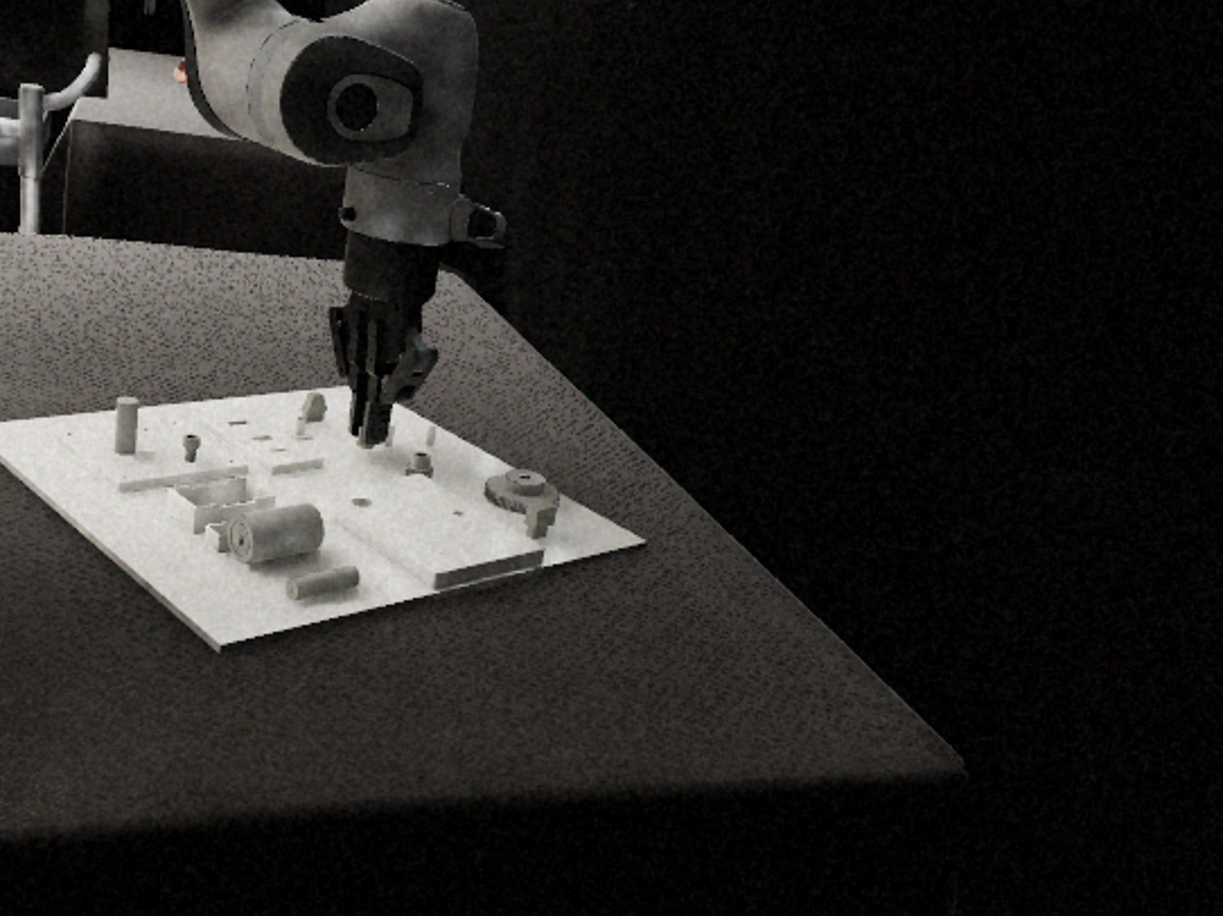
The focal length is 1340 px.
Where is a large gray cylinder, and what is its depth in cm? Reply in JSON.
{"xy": [289, 522], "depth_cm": 91.1}
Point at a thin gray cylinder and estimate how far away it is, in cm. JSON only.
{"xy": [323, 585], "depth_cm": 87.6}
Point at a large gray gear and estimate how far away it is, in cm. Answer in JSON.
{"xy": [511, 497], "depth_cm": 106.9}
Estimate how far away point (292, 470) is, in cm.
106.9
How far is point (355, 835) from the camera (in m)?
0.69
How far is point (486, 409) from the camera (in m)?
1.32
